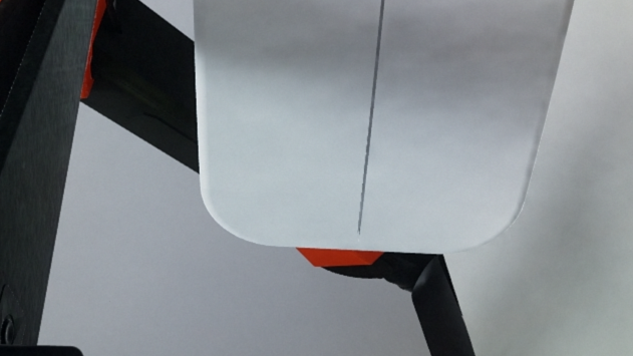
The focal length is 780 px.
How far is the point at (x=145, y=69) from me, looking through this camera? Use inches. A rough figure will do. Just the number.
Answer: 18
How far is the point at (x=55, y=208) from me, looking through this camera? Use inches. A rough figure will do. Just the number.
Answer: 4
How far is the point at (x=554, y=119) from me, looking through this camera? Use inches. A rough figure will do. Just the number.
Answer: 19
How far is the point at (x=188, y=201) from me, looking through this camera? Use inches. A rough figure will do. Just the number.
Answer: 37
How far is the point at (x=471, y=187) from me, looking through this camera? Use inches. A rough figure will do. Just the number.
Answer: 5
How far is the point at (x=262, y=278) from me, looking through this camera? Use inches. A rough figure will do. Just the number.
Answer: 40
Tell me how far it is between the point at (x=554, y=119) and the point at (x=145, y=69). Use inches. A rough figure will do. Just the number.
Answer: 10
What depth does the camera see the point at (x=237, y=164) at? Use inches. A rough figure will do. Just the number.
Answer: 5
